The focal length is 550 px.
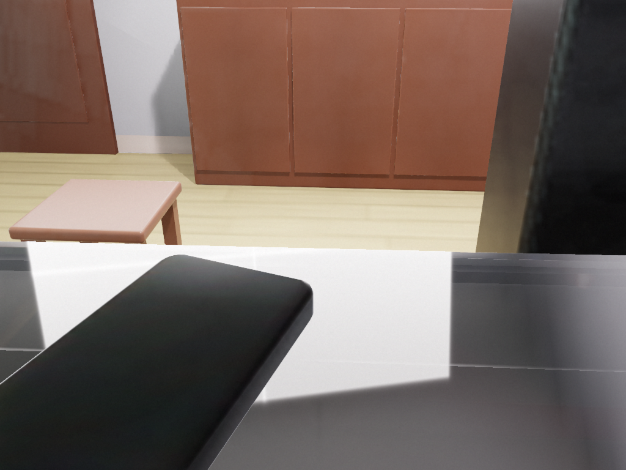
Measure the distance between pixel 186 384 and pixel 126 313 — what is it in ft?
0.189

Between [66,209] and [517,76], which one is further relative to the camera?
[66,209]

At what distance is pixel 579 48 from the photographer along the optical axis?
429mm

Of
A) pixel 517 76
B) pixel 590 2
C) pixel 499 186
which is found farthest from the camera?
pixel 499 186

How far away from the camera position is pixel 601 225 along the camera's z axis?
1.620 feet

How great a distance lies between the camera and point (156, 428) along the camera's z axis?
18.5 centimetres

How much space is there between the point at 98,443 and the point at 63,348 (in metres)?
0.058

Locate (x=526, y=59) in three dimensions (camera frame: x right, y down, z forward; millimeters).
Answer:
(199, -164, 514)

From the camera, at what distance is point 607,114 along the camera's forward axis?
0.450 metres

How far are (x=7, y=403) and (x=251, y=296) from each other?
0.105m

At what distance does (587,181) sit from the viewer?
0.476m

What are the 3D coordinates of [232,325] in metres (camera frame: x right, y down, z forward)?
(-0.034, 0.039, 0.236)

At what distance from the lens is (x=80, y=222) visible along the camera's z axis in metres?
1.225

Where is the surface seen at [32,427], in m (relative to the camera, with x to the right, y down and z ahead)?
(-0.094, 0.065, 0.186)

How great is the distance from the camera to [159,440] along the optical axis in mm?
180

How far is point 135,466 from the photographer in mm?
171

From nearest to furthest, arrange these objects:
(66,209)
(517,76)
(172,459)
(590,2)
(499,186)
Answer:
1. (172,459)
2. (590,2)
3. (517,76)
4. (499,186)
5. (66,209)

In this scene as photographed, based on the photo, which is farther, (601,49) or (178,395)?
(601,49)

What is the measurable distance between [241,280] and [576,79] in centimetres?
33.2

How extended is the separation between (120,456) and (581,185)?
1.435ft

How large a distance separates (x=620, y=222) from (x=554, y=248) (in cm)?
5.9

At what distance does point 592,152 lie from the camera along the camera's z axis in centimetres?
46.5
